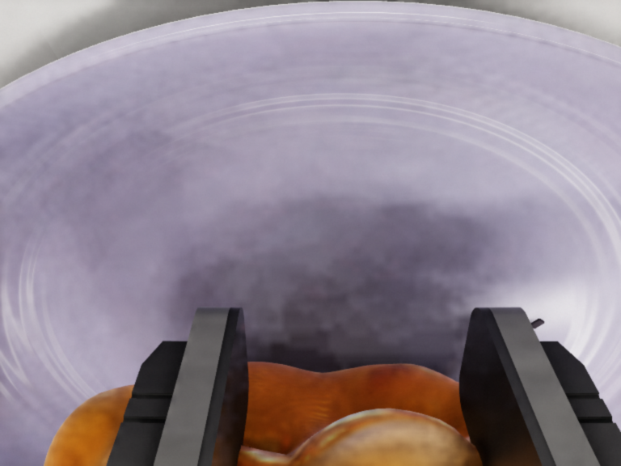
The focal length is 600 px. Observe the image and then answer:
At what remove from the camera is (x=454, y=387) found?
5.30 inches

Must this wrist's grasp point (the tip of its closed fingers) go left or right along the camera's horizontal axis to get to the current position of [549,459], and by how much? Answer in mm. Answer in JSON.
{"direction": "right", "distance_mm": 20}

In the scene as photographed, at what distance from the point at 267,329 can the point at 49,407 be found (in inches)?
2.67

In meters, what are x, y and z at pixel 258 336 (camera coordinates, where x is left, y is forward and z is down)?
(0.013, 0.153, 0.026)

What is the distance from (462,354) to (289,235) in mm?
62

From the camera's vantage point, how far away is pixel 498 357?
8.3 cm

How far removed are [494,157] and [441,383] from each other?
0.174ft

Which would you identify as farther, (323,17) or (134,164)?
(134,164)

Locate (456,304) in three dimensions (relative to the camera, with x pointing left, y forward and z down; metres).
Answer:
(-0.035, 0.145, 0.017)

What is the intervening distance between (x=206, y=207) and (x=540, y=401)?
2.93 inches

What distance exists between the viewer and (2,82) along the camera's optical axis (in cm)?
11.0

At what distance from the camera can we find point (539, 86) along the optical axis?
9.7cm

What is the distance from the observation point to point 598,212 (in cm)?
12.4

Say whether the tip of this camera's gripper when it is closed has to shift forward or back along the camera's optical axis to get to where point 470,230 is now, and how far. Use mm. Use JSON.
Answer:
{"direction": "forward", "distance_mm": 33}

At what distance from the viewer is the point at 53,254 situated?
0.435 feet

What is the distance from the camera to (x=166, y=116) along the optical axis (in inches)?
4.21

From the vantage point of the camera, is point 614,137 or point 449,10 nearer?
point 449,10

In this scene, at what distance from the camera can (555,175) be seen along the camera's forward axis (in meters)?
0.118

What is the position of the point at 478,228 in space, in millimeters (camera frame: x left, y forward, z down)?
(-36, 128, -1)

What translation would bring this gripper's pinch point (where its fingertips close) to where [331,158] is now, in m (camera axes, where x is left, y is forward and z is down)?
(0.003, 0.021, -0.036)

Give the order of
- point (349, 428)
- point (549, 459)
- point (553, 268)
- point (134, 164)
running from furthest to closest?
point (553, 268) → point (134, 164) → point (349, 428) → point (549, 459)

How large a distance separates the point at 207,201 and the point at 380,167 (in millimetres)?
36

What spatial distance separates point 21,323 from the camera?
146mm

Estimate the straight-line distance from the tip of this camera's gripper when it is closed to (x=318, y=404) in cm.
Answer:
3.4

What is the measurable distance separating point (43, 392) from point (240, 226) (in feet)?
0.267

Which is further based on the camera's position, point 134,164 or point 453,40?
point 134,164

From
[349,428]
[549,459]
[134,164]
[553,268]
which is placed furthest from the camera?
[553,268]
